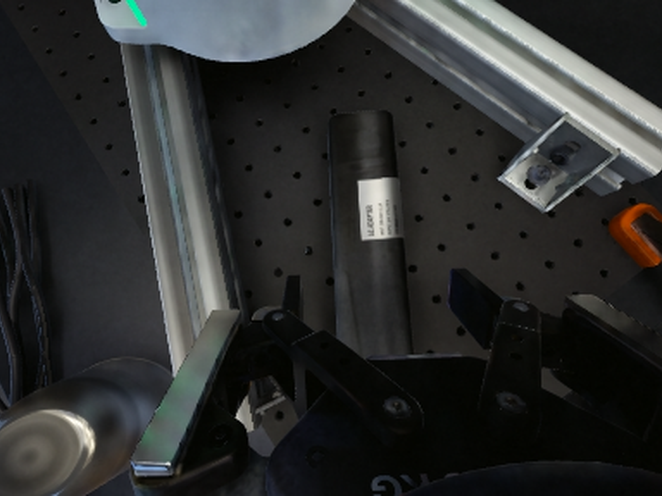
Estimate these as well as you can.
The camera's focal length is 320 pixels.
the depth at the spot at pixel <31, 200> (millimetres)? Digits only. 224
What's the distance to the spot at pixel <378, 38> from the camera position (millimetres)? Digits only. 249
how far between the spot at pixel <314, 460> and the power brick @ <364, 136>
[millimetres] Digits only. 182
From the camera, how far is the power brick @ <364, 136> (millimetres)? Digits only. 205
